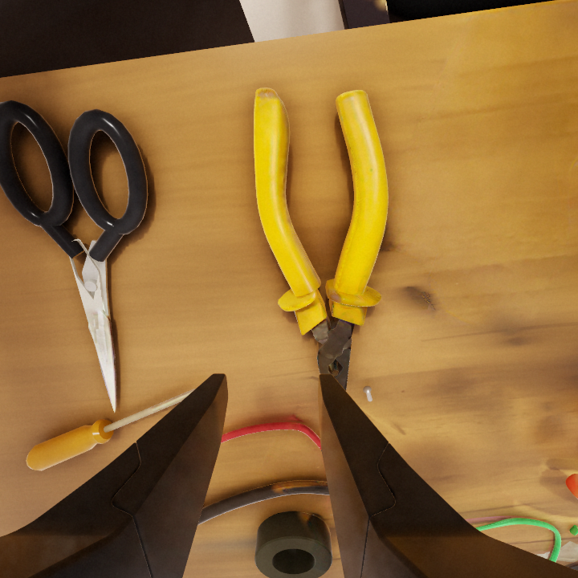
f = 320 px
> Report the point-to-point distance between the spot at (299,272) and the red wire @ (262,426).
[A] 76 centimeters [B] 21 centimeters [C] 40 centimeters [D] 11 centimeters
[D] 11 centimeters
> what depth is the green wire @ (502,523) at
[A] 24 centimeters [B] 12 centimeters
[A] 24 centimeters
> What's the depth of the yellow handled pliers @ (361,246) in this frame?
[A] 65 centimeters [B] 30 centimeters [C] 14 centimeters [D] 7 centimeters
[C] 14 centimeters
> how far between the yellow handled pliers @ (361,246) and the thick black cable @ (315,488)
[A] 18 centimeters [B] 27 centimeters
[A] 18 centimeters
